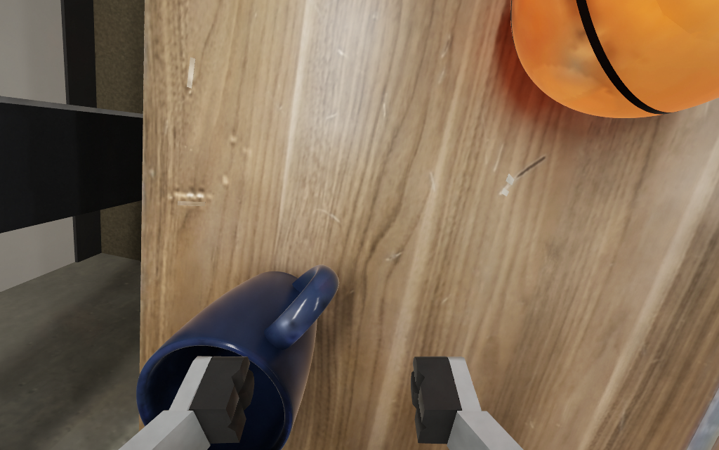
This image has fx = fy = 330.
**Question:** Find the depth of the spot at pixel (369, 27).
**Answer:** 0.211 meters.

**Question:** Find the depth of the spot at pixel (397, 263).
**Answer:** 0.249 meters.

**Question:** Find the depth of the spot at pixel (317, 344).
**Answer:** 0.271 meters.

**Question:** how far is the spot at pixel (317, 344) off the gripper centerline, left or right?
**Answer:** Looks like 0.027 meters to the left.

